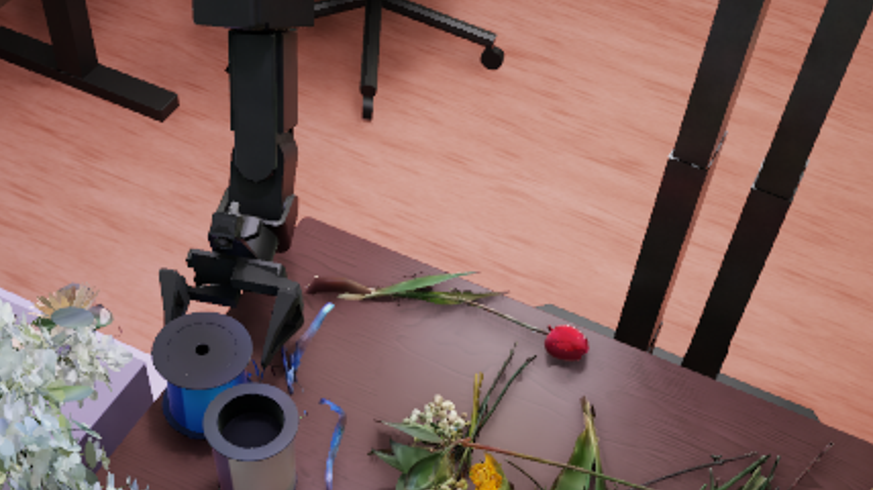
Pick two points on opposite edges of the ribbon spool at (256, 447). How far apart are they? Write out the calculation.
Physical size: about 7.9 cm
Edge pixels: (210, 446), (295, 449)
Size in the image = sqrt((295 - 210)^2 + (449 - 446)^2) = 85 px
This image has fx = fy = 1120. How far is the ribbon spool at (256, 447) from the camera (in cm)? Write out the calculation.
Depth = focal length * physical size / size in the image = 1120 * 7.9 / 85 = 104.1 cm
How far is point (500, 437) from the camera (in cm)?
116.1
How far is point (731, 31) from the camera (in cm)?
108.7
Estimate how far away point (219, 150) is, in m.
2.522
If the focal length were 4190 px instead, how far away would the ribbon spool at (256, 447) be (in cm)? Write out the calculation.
Depth = focal length * physical size / size in the image = 4190 * 7.9 / 85 = 389.4 cm
